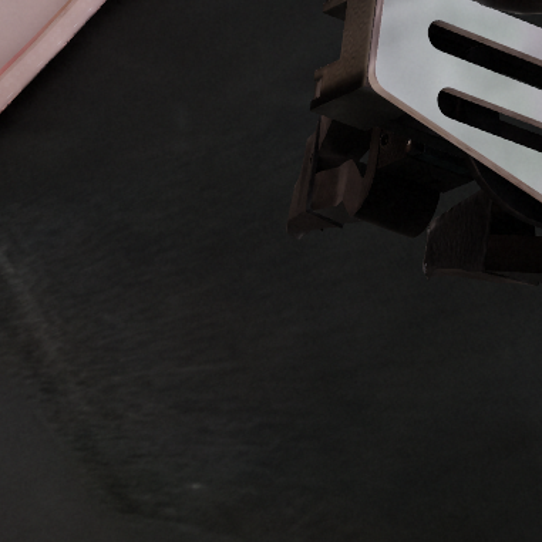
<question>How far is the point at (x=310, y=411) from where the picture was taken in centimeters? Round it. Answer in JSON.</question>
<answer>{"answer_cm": 94}</answer>
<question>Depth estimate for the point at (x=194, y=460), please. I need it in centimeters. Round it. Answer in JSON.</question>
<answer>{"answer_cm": 94}</answer>
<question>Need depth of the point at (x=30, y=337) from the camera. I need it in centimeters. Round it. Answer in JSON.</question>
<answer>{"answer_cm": 95}</answer>
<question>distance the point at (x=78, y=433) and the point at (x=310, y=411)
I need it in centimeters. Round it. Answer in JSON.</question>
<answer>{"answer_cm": 7}</answer>
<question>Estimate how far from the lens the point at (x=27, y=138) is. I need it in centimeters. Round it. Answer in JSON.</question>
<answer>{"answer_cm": 97}</answer>
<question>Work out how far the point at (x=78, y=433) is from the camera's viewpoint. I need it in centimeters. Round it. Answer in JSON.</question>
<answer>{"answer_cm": 94}</answer>
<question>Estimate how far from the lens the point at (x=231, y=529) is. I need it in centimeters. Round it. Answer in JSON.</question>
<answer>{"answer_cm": 93}</answer>
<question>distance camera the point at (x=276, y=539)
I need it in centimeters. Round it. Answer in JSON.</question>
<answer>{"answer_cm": 93}</answer>
